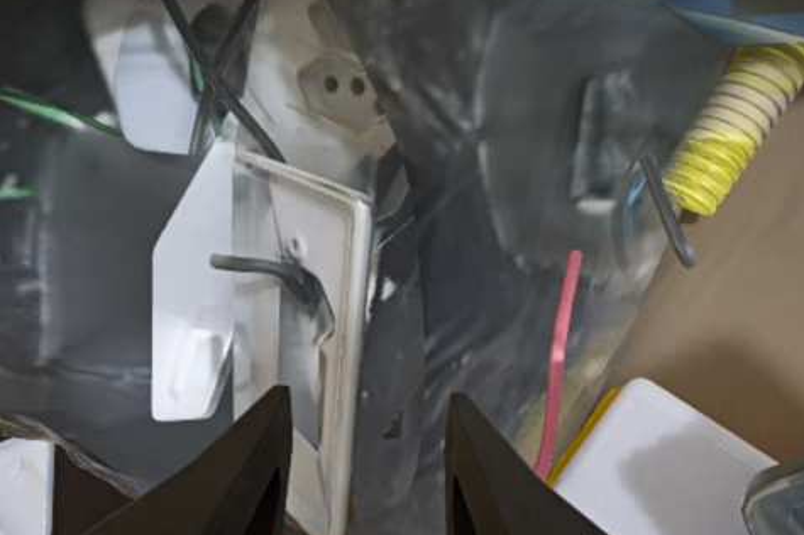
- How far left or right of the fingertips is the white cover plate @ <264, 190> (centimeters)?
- It comes to 4 cm left.
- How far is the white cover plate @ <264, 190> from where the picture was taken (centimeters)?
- The depth is 19 cm.
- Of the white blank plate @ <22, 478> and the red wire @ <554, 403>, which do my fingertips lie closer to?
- Go with the red wire.
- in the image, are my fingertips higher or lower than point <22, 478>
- In the image, the fingertips appear higher than point <22, 478>.
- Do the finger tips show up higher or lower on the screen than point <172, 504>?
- The finger tips are higher in the picture.
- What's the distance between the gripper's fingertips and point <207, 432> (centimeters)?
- Approximately 20 cm.
